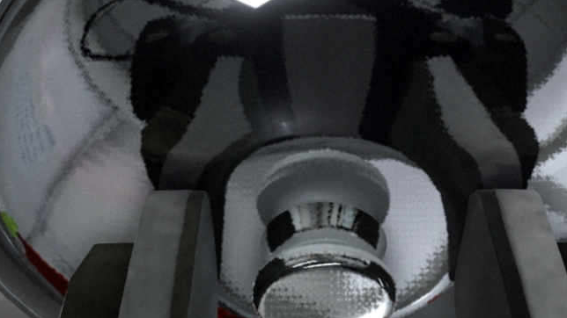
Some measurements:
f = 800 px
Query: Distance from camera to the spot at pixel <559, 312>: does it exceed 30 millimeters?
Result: Yep.
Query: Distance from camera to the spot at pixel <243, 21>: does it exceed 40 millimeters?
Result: Yep.
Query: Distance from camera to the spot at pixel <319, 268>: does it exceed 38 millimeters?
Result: Yep.
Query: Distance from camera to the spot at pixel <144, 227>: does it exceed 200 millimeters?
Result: Nope.
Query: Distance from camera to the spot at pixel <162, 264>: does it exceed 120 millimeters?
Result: Nope.
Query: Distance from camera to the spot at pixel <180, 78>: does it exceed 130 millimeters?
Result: Nope.
